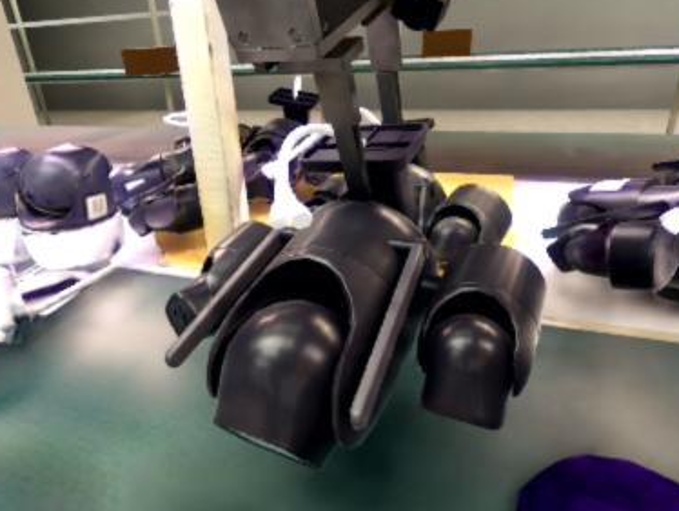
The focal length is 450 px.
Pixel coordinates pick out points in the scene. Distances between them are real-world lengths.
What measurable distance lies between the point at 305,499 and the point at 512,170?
2.394 ft

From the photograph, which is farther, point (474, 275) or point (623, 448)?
point (623, 448)

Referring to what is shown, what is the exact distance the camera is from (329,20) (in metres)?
0.17

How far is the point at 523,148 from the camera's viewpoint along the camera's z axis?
982 mm

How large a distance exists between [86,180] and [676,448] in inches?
21.73

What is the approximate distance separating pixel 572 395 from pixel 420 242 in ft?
0.63

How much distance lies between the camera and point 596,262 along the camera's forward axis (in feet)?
1.32

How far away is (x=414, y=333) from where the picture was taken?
266 millimetres

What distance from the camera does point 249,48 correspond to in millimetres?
183

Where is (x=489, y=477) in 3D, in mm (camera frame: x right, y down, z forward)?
(92, 134, 294)

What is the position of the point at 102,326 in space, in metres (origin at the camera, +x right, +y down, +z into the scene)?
(-0.237, 0.068, 0.449)

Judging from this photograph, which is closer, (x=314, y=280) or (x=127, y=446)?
(x=314, y=280)

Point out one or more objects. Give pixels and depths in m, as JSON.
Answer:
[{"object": "black multi-lobed fixture", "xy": [373, 284], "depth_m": 0.242}]

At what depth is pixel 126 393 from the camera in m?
0.37

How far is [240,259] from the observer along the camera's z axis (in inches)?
12.05

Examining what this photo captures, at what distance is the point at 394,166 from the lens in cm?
26.2

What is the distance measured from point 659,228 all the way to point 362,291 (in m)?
0.28

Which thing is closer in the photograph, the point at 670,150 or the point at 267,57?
the point at 267,57
